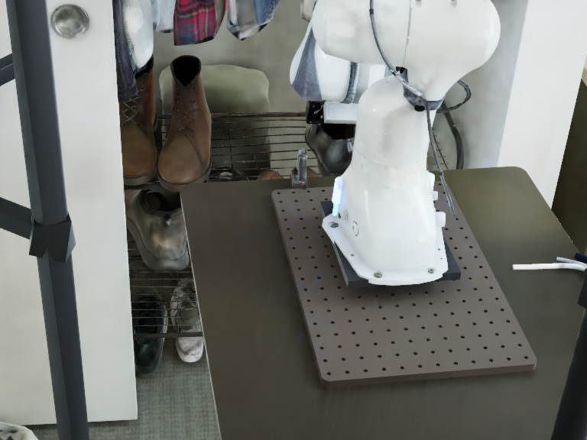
**Depth to the shoe rack near (249, 114), please.**
7.8 feet

**How far away from the viewer does the brown shoe near (182, 143) sit?**
7.1 feet

**Find the distance between the point at (157, 28) and the brown shoe near (182, 143).**
0.9 feet

**How far do you reckon the point at (410, 418) is from the shoe rack near (249, 114)?**
3.8 feet

**Quick one: depth of the point at (248, 148)?**
8.3 feet

**Give the depth of the point at (157, 28) relative to the camera.**
6.5 feet

